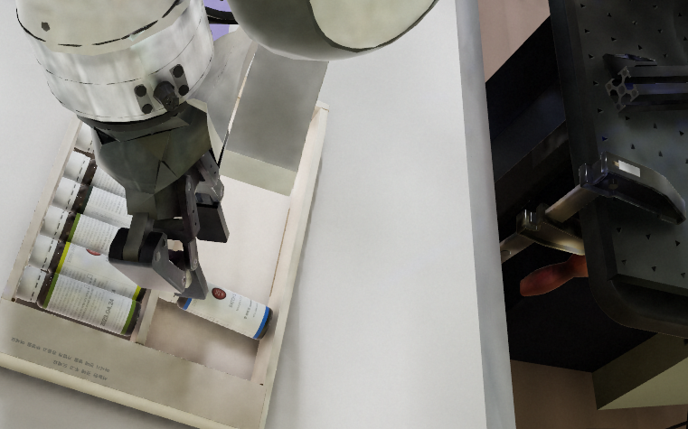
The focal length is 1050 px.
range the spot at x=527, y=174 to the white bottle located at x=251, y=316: 93.3cm
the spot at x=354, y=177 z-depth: 84.3cm
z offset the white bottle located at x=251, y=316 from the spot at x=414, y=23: 27.8cm
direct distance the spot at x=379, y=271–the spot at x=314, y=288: 6.0cm
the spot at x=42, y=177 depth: 72.6cm
